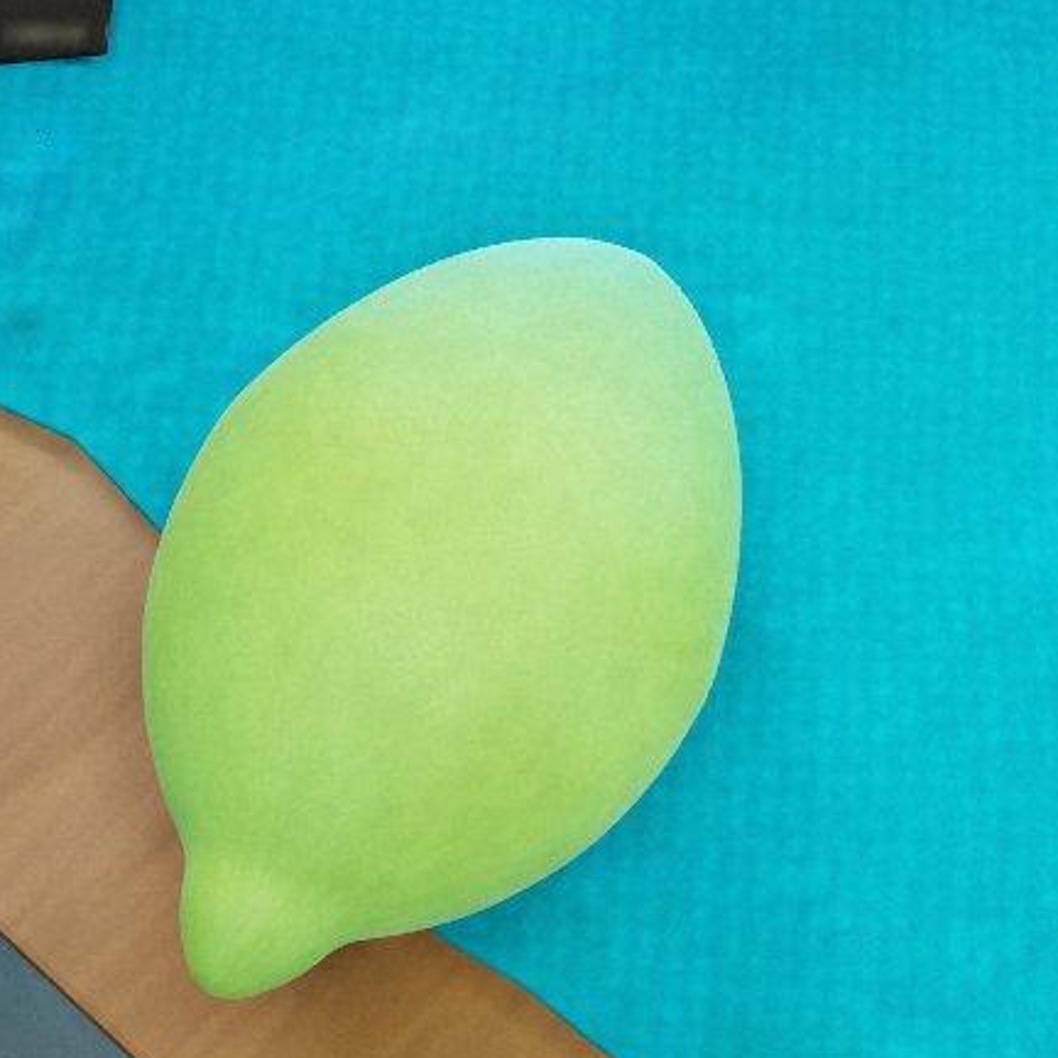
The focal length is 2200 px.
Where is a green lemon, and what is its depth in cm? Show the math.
Pixel: (383, 623)
Endpoints: (144, 704), (741, 479)
Size in pixels = sqrt((741 - 144)**2 + (704 - 479)**2) = 638 px
True size ~ 5.1 cm
Distance = focal length * true size / size in pixels = 2200 * 5.1 / 638 = 17.6 cm
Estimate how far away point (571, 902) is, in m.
0.203
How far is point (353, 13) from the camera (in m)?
0.244
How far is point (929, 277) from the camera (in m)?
0.233
